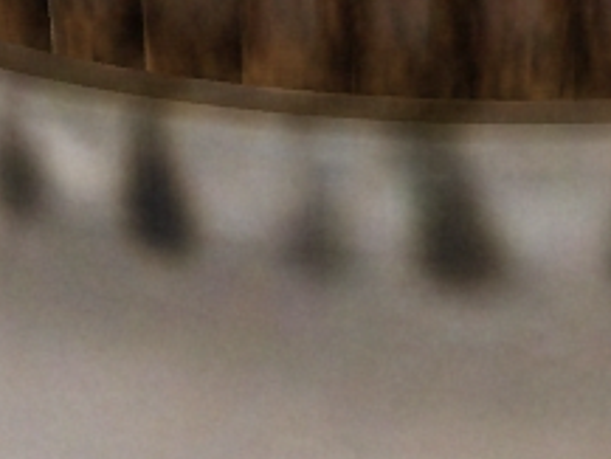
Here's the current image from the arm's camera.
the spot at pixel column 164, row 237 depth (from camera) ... 76 mm
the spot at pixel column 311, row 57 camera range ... 74 mm
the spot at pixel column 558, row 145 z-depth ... 71 mm
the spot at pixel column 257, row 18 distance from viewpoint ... 74 mm
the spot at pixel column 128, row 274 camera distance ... 77 mm
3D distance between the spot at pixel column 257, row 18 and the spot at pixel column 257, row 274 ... 10 mm
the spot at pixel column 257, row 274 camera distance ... 75 mm
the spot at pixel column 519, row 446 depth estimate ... 77 mm
